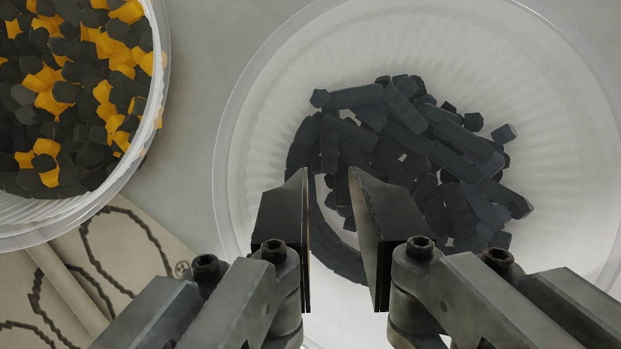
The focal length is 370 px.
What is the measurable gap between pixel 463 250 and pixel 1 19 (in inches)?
9.24

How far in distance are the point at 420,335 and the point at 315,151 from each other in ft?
0.377

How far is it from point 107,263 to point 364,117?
0.488ft

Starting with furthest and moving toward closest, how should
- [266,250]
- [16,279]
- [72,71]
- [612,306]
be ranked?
1. [16,279]
2. [72,71]
3. [266,250]
4. [612,306]

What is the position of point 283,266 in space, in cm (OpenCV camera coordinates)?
(-0.5, 1.8, 7.0)

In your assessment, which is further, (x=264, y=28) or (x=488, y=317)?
(x=264, y=28)

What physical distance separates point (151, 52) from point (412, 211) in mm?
136

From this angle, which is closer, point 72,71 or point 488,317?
point 488,317

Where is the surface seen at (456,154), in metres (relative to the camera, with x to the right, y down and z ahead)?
(0.066, -0.009, 0.168)

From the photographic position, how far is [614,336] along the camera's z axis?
0.046 meters

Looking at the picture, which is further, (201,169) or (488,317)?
(201,169)

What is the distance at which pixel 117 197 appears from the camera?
0.184 meters

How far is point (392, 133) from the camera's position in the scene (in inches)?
6.75

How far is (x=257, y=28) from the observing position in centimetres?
18.8

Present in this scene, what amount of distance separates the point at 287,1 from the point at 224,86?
5.4 centimetres

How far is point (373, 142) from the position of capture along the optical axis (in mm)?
169

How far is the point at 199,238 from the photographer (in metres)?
0.186

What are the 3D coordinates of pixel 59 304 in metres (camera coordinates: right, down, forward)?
(-0.130, 0.067, 0.183)

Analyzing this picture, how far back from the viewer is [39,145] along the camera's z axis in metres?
0.160

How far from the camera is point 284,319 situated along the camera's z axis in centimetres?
7.3

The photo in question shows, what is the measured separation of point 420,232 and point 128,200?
15.6 centimetres

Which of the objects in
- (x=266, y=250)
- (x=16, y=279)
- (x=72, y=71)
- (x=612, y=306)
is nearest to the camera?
(x=612, y=306)

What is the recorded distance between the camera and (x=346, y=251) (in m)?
0.176
